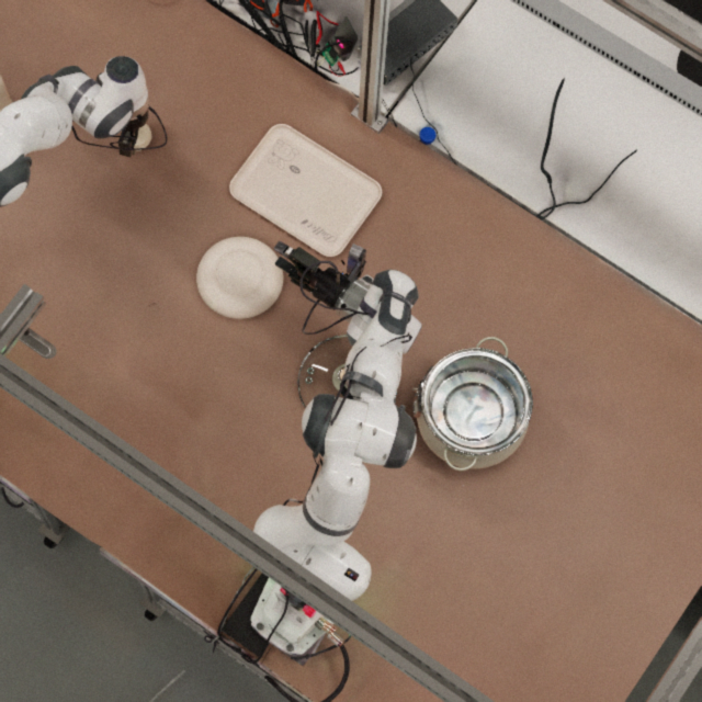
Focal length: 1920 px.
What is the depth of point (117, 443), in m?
3.06
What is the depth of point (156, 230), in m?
4.41
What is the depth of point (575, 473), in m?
4.26
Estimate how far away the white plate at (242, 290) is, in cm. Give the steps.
Physical span: about 19.5 cm
Opposite edges: (196, 278), (282, 278)
Span in the image = 282 - 196 = 86 px
Depth = focal length * physical span / span in the image = 1920 * 19.5 / 86 = 435.3 cm
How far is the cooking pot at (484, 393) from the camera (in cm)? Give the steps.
Physical span: about 26.1 cm
Opposite edges: (421, 434), (528, 381)
Span in the image = sqrt((528 - 421)^2 + (434 - 381)^2) = 119 px
Depth = focal length * physical span / span in the image = 1920 * 26.1 / 119 = 421.1 cm
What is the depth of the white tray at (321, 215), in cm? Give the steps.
Physical span: about 30.6 cm
Opposite edges: (251, 154), (360, 225)
Span in the image = sqrt((360 - 251)^2 + (225 - 154)^2) = 130 px
Depth = focal length * physical span / span in the image = 1920 * 30.6 / 130 = 451.9 cm
